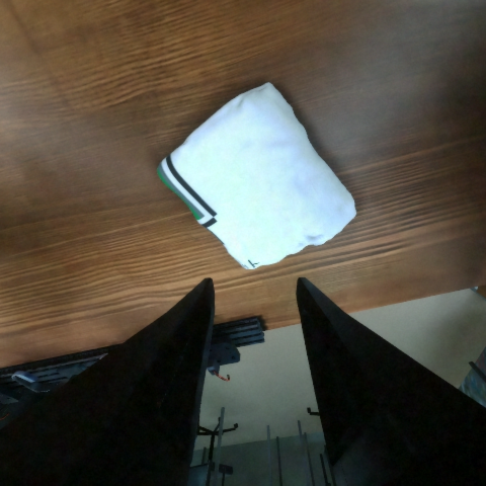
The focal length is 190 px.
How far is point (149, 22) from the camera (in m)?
0.158
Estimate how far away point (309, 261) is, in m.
0.300
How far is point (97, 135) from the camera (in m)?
0.198
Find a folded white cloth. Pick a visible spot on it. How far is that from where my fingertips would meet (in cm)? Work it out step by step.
Where the fingertips would meet: at (255, 288), depth ≈ 10.2 cm
Folded white cloth: at (228, 180), depth ≈ 19.5 cm
Ahead = object depth − fingertip depth = 19.5 − 10.2 = 9.3 cm
Right of the fingertips ≈ -3.2 cm
Down from the fingertips ≈ -8.7 cm
Straight-line distance = √(ahead² + right² + down²) = √(9.3² + (-3.2)² + (-8.7)²) = 13.1 cm
